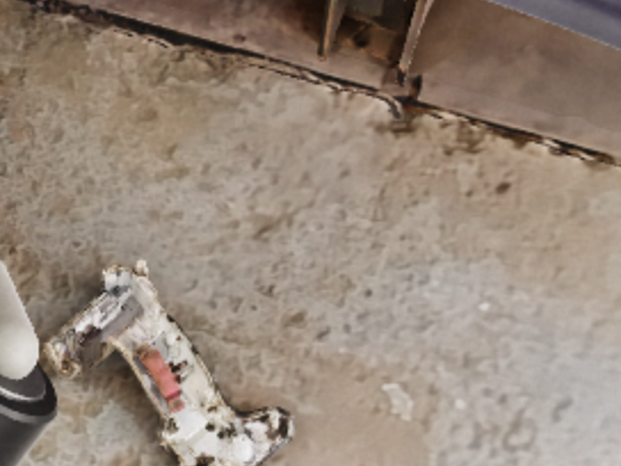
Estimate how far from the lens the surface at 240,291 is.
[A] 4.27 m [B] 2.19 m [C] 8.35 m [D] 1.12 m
A
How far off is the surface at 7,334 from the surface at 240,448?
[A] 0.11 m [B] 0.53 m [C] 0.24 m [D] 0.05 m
B
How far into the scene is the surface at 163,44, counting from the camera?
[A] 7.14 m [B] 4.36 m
B
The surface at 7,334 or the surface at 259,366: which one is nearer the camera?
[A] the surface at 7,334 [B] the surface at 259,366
A
